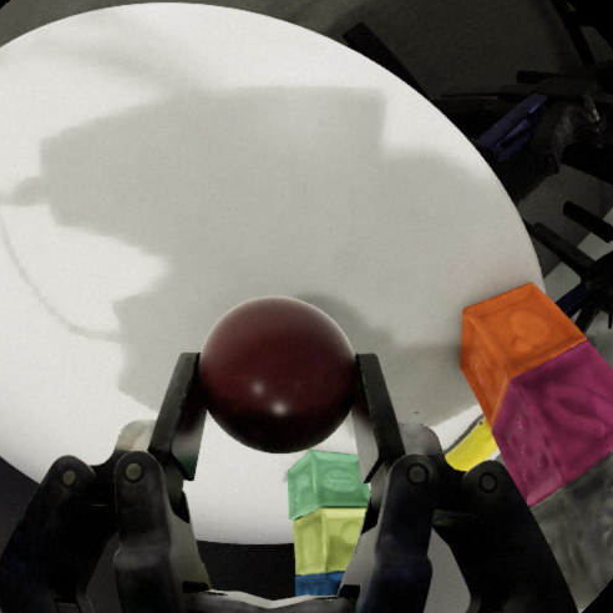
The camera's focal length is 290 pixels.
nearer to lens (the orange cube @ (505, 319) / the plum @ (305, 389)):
plum
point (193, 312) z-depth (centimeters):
13.5
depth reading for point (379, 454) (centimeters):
6.2
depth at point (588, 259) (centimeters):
22.4
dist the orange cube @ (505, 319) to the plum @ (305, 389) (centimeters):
12.4
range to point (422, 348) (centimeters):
16.3
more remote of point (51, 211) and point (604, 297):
point (604, 297)
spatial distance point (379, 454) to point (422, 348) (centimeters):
11.4
